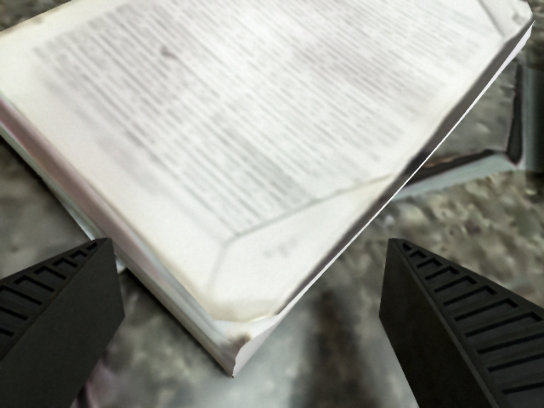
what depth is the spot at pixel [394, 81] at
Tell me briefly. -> Looks like 15.6 cm.
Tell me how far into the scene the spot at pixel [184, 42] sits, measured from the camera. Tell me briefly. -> About 14.7 cm.
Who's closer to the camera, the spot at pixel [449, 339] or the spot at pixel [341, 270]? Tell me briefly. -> The spot at pixel [449, 339], it seems.
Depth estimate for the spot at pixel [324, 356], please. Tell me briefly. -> 13.7 cm.
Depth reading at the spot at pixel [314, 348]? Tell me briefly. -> I'd estimate 13.8 cm.
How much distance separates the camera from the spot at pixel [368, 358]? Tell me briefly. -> 13.9 cm, roughly.
